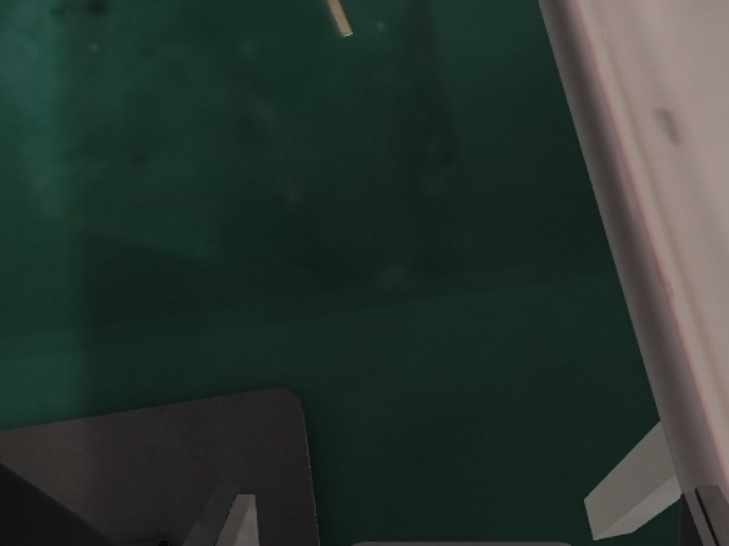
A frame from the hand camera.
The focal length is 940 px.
From the viewpoint of this photo, point (92,502) is 103.2 cm away.
The camera sees point (284,463) at a depth of 104.4 cm.
The direct distance between point (92,502) and point (294,463) works out to 20.9 cm.
From the viewpoint of this photo, point (93,459) is 105.1 cm away.
The camera sees point (205,490) at a depth of 103.4 cm.
The estimated depth of point (683,495) from the camera is 16.3 cm.
Point (178,522) appears at a camera distance of 102.1 cm.
Going straight from point (683,495) to point (93,459) covers 96.4 cm.
